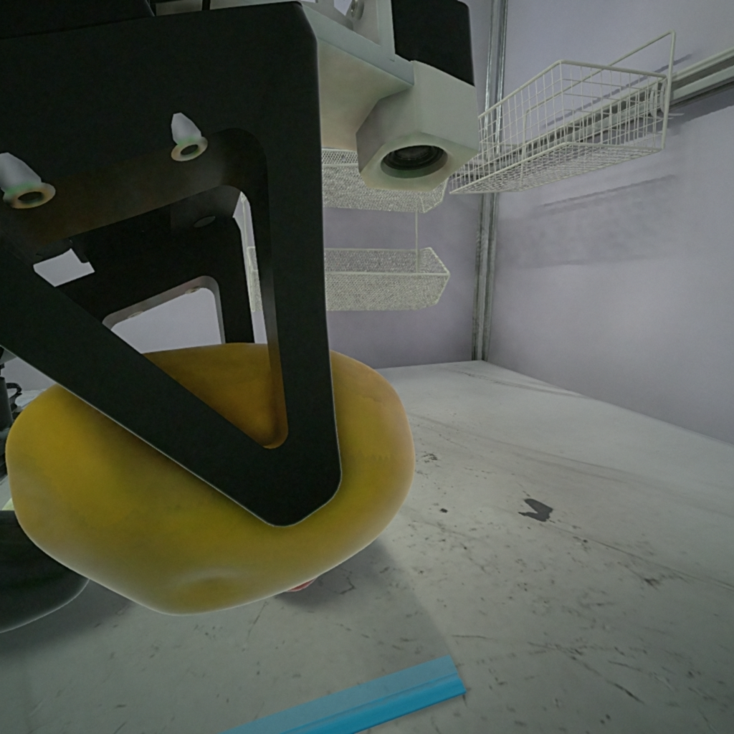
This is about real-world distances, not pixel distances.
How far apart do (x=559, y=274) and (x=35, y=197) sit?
2.518 ft

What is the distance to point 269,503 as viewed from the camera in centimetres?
7.3

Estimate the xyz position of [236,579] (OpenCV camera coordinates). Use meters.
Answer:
(-0.027, 0.043, 0.087)

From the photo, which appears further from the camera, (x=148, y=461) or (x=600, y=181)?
(x=600, y=181)

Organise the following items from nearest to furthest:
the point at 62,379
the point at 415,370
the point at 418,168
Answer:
the point at 62,379 < the point at 418,168 < the point at 415,370

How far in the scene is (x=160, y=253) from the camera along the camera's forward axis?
5.32 inches

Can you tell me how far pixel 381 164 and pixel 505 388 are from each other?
0.586m

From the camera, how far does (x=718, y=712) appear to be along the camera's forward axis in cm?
17.8

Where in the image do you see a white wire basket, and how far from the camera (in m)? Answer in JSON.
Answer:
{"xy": [665, 110], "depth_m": 0.479}

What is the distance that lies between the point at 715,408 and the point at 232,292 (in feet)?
1.871

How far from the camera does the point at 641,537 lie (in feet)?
0.968

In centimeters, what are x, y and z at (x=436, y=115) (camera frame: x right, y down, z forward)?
(1.9, -6.9, 11.8)

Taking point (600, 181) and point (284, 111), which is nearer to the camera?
point (284, 111)

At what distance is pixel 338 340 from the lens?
33.53 inches

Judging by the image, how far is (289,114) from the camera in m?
0.065

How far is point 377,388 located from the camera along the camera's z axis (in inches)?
4.02

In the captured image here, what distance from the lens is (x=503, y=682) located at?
19.3cm

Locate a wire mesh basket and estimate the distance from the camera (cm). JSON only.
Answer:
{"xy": [434, 299], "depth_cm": 74.0}

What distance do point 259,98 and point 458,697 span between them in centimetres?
22.8
